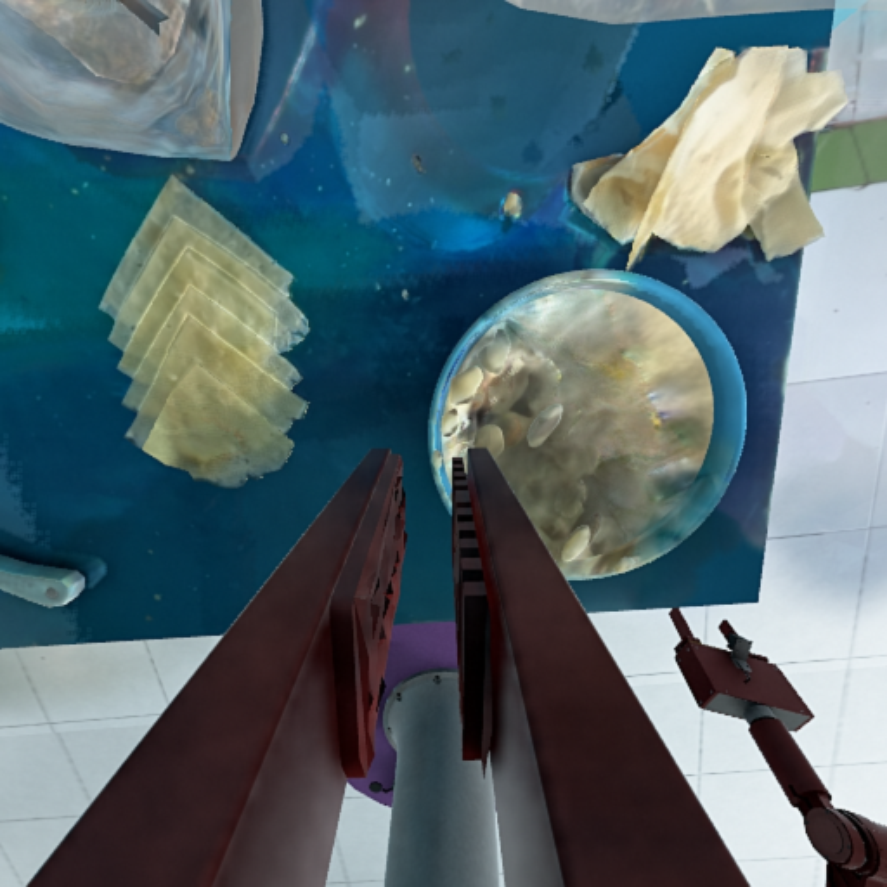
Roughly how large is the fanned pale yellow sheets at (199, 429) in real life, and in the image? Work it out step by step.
Real span ≈ 5.9 cm
Opposite edges: (166, 403), (259, 478)
Apparent span = √((259 − 166)² + (478 − 403)²) = 119 px
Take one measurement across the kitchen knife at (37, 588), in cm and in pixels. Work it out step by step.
Real span ≈ 2.0 cm
Opposite edges: (35, 602), (43, 566)
Apparent span = √((43 − 35)² + (602 − 566)²) = 37 px
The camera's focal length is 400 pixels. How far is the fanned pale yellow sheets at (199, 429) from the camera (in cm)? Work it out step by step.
Depth = focal length × real span ÷ apparent span = 400 × 5.9 ÷ 119 = 19.8 cm
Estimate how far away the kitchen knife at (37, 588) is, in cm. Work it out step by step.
Depth = focal length × real span ÷ apparent span = 400 × 2.0 ÷ 37 = 21.6 cm
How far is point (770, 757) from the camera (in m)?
0.532
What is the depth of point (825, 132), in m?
0.803
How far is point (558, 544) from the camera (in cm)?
17.3
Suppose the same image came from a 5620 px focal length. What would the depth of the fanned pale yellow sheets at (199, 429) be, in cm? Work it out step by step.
Depth = focal length × real span ÷ apparent span = 5620 × 5.9 ÷ 119 = 278.6 cm
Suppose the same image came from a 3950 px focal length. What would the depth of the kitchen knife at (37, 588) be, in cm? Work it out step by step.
Depth = focal length × real span ÷ apparent span = 3950 × 2.0 ÷ 37 = 213.5 cm
